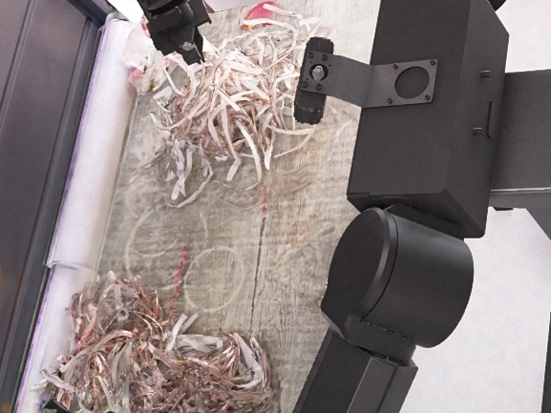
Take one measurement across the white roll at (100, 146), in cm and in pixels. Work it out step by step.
True size ≈ 9.5 cm
Opposite edges: (76, 140), (125, 152)
Apparent size = sqrt((125 - 76)^2 + (152 - 140)^2) = 50 px
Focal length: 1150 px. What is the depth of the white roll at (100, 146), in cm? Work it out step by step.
Depth = focal length * true size / apparent size = 1150 * 9.5 / 50 = 218.5 cm
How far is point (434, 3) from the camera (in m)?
1.266
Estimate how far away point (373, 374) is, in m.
1.164
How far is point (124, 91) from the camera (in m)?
2.188
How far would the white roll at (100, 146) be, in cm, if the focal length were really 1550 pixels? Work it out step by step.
Depth = focal length * true size / apparent size = 1550 * 9.5 / 50 = 294.5 cm
